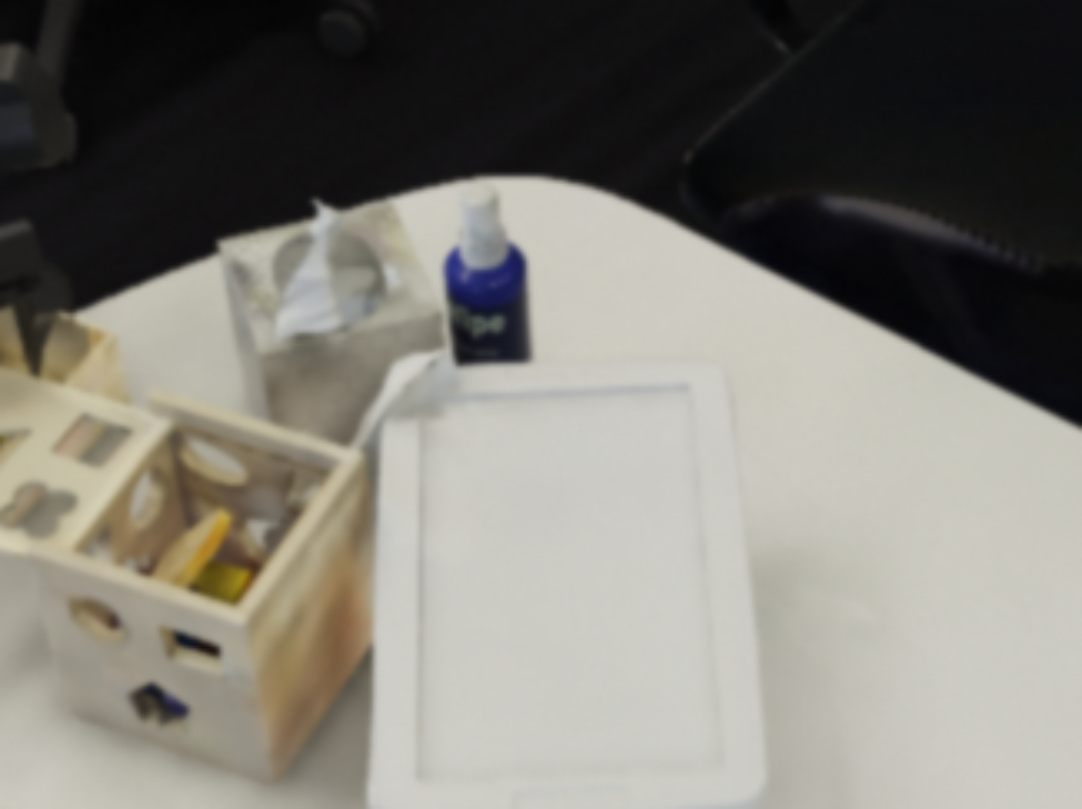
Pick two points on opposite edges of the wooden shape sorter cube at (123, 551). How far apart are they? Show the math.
True size ≈ 19.2 cm
Endpoints: (69, 708), (177, 396)
Size in the image = √((177 − 69)² + (708 − 396)²) = 330 px
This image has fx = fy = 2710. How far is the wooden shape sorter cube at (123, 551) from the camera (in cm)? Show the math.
Depth = focal length × true size / size in the image = 2710 × 19.2 / 330 = 157.7 cm
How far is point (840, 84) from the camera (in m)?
2.213
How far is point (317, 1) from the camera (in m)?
3.357
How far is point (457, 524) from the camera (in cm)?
151.8
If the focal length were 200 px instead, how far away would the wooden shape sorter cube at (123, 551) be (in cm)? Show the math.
Depth = focal length × true size / size in the image = 200 × 19.2 / 330 = 11.6 cm
